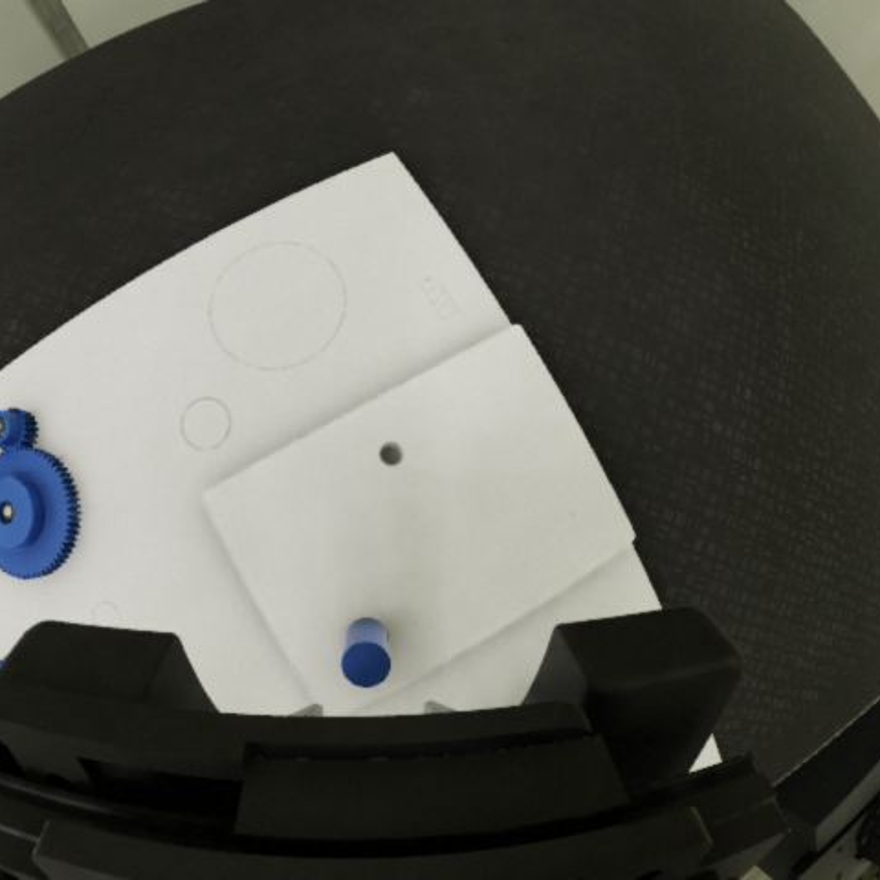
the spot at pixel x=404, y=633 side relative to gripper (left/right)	Right
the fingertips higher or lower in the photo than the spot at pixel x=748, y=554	Lower
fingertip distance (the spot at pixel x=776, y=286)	32 centimeters
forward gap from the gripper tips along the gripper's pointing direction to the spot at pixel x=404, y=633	5 centimeters
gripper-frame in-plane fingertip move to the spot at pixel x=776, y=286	25 centimeters right, then 14 centimeters up
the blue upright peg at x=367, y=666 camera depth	16 centimeters
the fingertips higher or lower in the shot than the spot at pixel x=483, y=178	Lower
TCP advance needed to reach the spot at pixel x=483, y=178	16 centimeters
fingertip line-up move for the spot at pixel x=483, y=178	6 centimeters right, then 17 centimeters up
